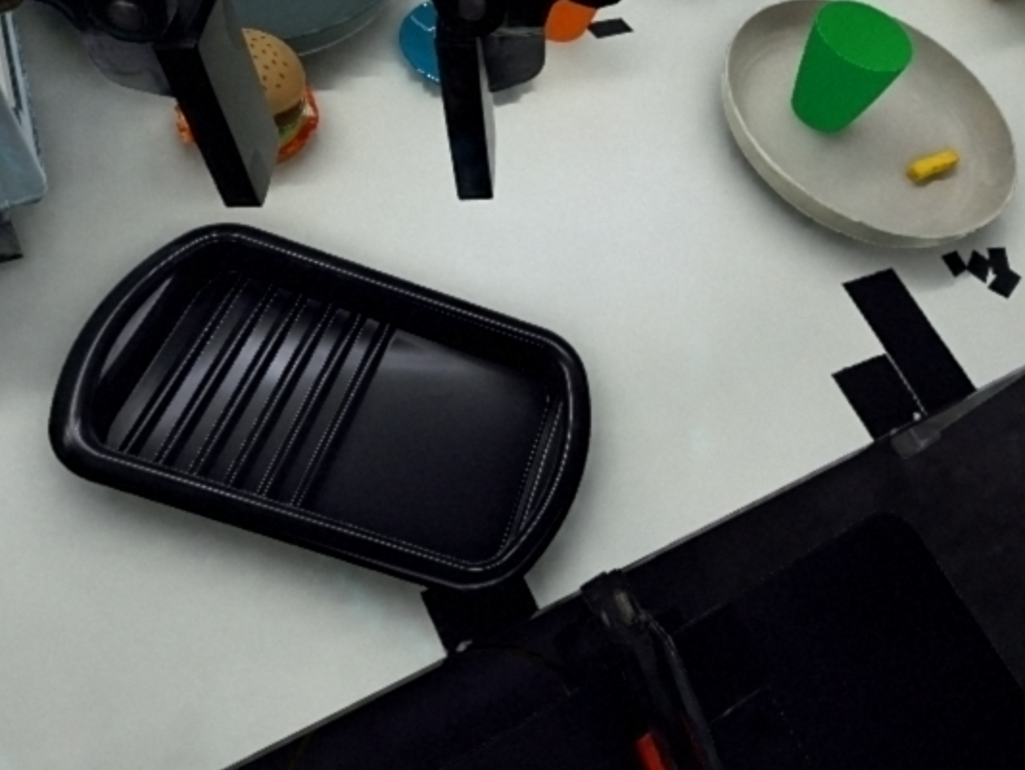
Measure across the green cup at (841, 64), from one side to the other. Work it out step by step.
Physical size ≈ 7.2 cm
Opposite edges: (810, 32), (876, 99)
Size in pixels = √((876 − 810)² + (99 − 32)²) = 94 px
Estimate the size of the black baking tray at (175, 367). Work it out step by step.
Physical size ≈ 25.7 cm
Opposite edges: (83, 326), (579, 482)
Size in pixels = √((579 − 83)² + (482 − 326)²) = 520 px
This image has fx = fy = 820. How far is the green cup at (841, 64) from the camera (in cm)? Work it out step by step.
Distance = focal length × physical size / size in pixels = 820 × 7.2 / 94 = 62.8 cm
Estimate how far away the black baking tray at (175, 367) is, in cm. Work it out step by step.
Distance = focal length × physical size / size in pixels = 820 × 25.7 / 520 = 40.5 cm
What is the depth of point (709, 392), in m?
0.52
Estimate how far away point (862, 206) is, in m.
0.63
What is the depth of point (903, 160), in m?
0.67
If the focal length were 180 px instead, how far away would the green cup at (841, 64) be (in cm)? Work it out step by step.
Distance = focal length × physical size / size in pixels = 180 × 7.2 / 94 = 13.8 cm
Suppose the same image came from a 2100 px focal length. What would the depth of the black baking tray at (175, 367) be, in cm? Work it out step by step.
Distance = focal length × physical size / size in pixels = 2100 × 25.7 / 520 = 103.8 cm
